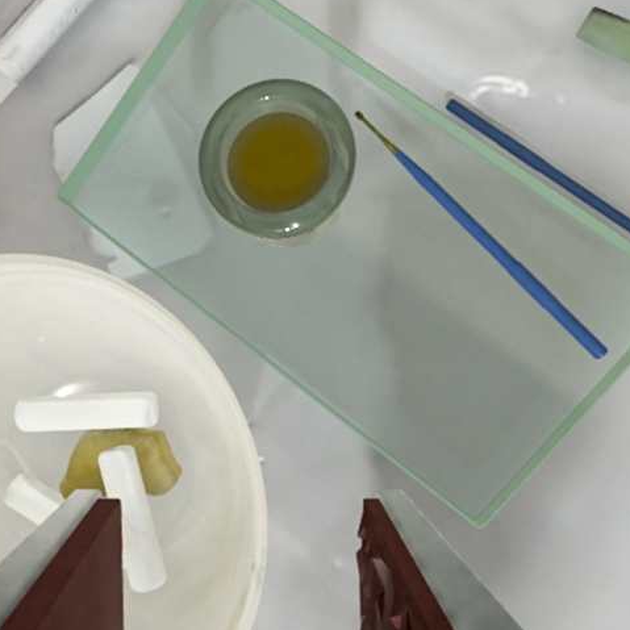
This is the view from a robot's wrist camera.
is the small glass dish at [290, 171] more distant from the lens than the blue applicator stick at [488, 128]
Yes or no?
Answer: No.
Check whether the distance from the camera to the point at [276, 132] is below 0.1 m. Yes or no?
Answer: No.
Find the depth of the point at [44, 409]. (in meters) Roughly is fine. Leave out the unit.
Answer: 0.17
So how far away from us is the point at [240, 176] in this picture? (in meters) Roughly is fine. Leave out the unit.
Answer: 0.15
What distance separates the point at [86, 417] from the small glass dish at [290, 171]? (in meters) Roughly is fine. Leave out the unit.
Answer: 0.09
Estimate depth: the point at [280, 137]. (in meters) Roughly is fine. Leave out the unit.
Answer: 0.15
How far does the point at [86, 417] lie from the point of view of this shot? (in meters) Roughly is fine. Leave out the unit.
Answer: 0.17
